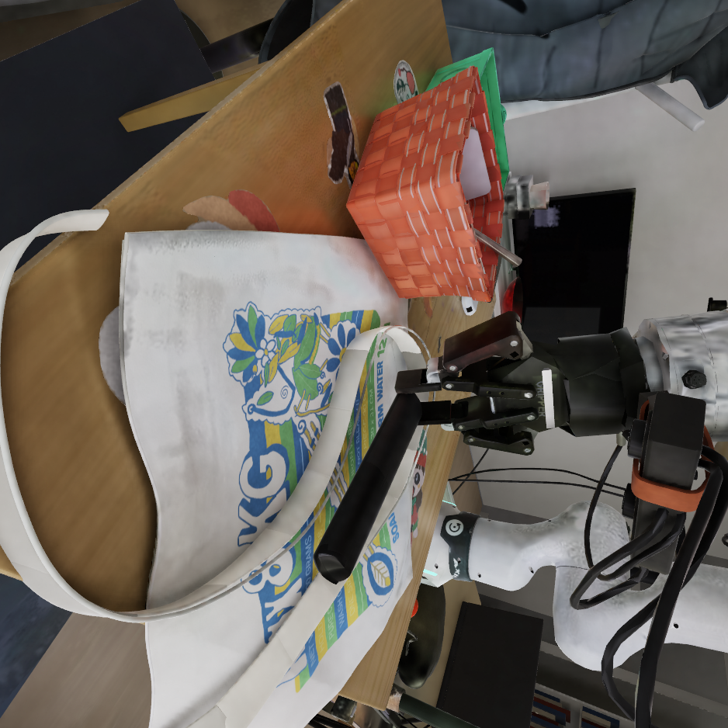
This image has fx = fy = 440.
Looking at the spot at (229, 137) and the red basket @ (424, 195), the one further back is the red basket @ (424, 195).
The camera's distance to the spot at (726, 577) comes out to 62.7 cm.
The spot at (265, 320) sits 25.1 cm from the camera.
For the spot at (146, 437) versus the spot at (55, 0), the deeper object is the spot at (55, 0).
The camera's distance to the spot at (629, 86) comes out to 59.5 cm.
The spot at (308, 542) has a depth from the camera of 30.1 cm.
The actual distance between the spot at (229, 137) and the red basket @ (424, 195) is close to 12.1 cm.
